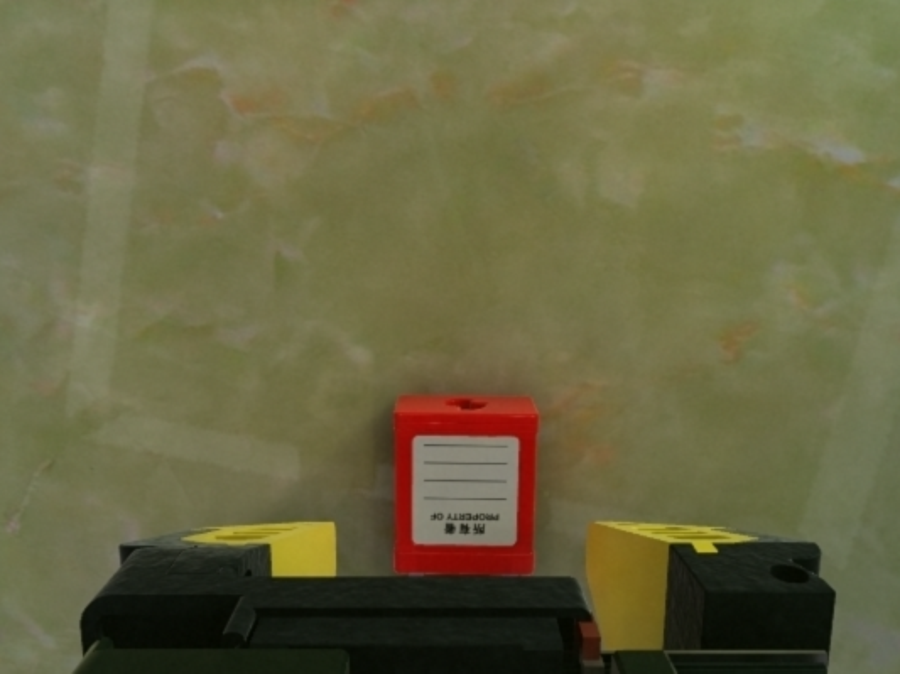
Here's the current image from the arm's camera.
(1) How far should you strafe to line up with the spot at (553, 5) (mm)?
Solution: 24 mm to the right
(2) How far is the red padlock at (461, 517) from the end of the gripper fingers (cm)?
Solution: 1.0 cm
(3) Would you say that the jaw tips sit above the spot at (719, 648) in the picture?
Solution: yes
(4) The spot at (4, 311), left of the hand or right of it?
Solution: left
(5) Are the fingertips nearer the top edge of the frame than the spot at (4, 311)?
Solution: no
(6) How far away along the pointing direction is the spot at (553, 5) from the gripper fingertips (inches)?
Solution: 1.3 in
